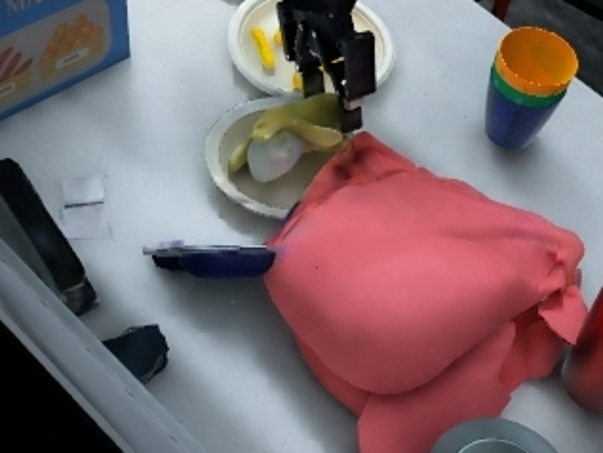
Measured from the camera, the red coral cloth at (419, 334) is thirty-two inches away.
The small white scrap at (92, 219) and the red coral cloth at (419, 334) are thirteen inches apart.
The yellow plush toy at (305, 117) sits thirty-nine inches from the camera.
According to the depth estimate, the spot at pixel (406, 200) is thirty-six inches from the camera.
